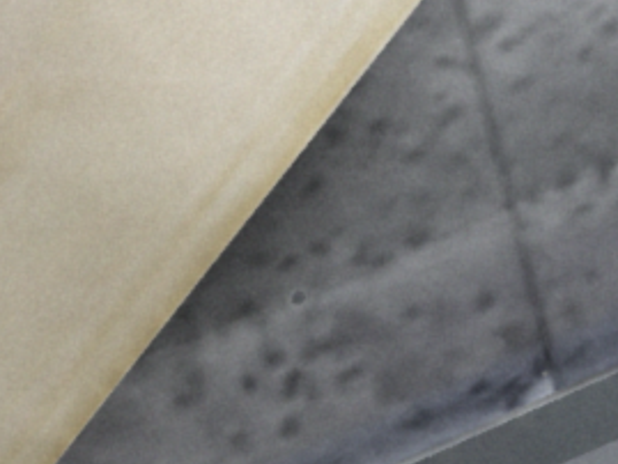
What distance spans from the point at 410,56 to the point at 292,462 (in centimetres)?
3.7

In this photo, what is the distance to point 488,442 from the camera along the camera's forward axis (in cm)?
53.0

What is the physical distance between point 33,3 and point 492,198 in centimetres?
5.0

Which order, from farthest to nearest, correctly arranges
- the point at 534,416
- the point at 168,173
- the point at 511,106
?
the point at 534,416, the point at 511,106, the point at 168,173

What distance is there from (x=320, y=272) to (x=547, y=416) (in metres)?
0.412

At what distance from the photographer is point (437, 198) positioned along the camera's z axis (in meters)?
0.132

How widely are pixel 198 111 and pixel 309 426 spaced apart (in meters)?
0.042

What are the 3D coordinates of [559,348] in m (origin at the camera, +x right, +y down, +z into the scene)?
(0.022, 0.010, 0.142)

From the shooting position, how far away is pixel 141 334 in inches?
4.27

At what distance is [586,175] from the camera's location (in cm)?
13.6

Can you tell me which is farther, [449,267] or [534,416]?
[534,416]

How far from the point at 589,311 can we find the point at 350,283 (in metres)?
0.023

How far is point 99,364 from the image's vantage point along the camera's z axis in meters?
0.108

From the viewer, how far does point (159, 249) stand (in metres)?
0.106

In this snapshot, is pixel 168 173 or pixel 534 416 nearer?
pixel 168 173

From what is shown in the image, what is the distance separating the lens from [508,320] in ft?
0.457

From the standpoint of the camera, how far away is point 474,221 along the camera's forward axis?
0.440 ft

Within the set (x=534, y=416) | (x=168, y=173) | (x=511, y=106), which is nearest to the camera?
(x=168, y=173)

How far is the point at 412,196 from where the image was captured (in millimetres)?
131

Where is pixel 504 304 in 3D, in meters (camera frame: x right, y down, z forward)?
(0.016, 0.006, 0.139)

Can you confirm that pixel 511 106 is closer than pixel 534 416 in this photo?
Yes

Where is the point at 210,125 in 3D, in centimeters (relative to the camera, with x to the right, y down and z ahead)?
(-0.6, -0.7, 10.4)
